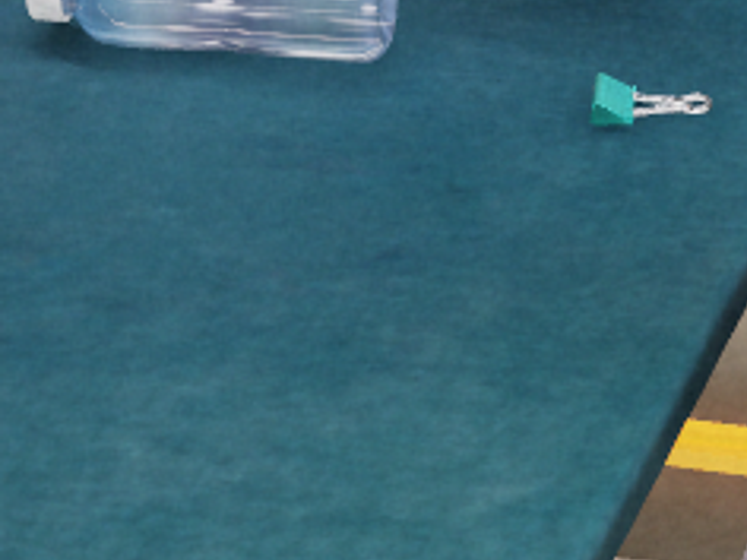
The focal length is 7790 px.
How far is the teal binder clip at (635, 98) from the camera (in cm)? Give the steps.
True size ≈ 5.8 cm
Endpoints: (592, 98), (708, 98)
Size in the image = 708 - 592 = 116 px
Depth = focal length · true size / size in the image = 7790 · 5.8 / 116 = 389.5 cm
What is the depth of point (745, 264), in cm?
370.9
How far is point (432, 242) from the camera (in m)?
3.725
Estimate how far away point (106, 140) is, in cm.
381.8
